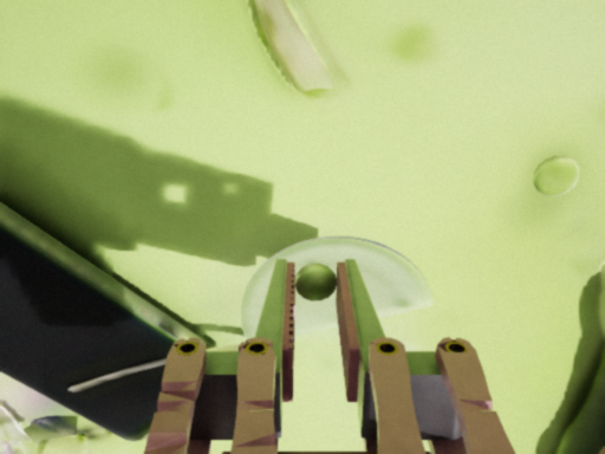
Based on the wrist camera, what up or down move of the end effector aligns it with the thin stalk at (101, 380)? down by 5.8 centimeters
What lateral offset separates the thin stalk at (101, 380) from the gripper's fingertips? left by 9.8 centimeters
If we only count the gripper's forward direction, how far is the thin stalk at (101, 380) from the fingertips? 1.7 centimeters
